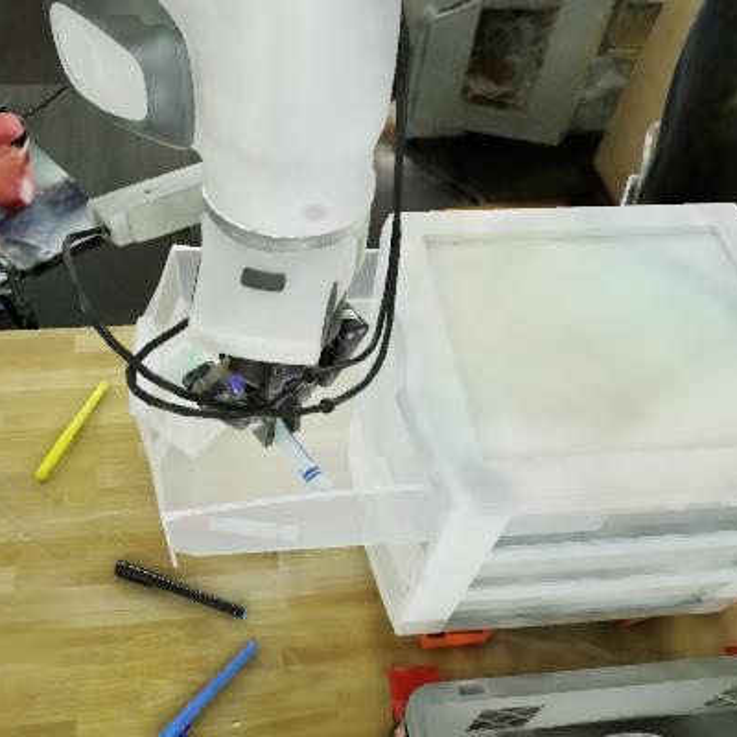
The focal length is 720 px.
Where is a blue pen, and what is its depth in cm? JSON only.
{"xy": [231, 671], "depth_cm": 65.5}
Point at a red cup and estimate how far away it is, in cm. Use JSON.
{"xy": [4, 152], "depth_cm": 95.0}
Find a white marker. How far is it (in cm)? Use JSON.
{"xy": [317, 476], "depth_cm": 50.9}
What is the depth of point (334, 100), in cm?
28.9
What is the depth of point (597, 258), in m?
0.58
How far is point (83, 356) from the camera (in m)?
0.88
